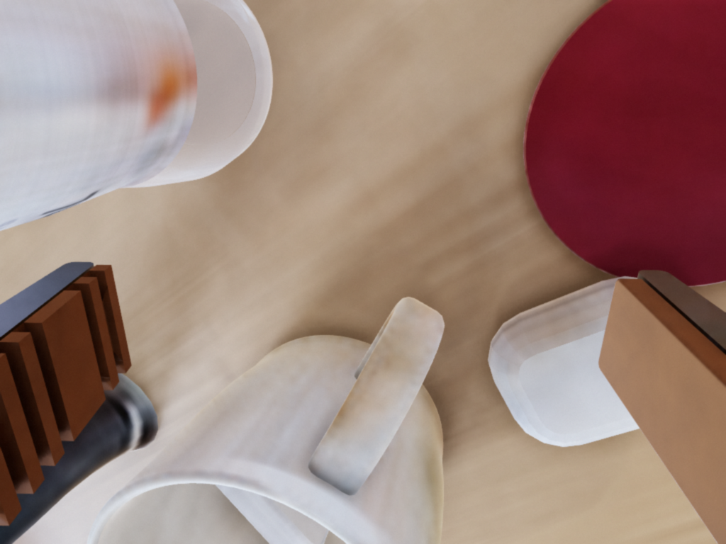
1. depth from camera for the spot at pixel (x=627, y=392)
A: 137 millimeters
B: 67 millimeters
B
2. How far is the spot at pixel (x=130, y=387) to the spot at pixel (x=303, y=355)?
A: 136 millimeters
B: 95 millimeters
C: 195 millimeters
B
3. depth from camera for the spot at pixel (x=176, y=17)
A: 212 millimeters
B: 386 millimeters
C: 702 millimeters
D: 117 millimeters
D
4. In this image, which is closer: the spot at pixel (x=130, y=387) or the spot at pixel (x=303, y=355)?
A: the spot at pixel (x=303, y=355)
B: the spot at pixel (x=130, y=387)
A
5. Camera distance of the spot at pixel (x=630, y=58)?
A: 294 millimeters
B: 136 millimeters
B
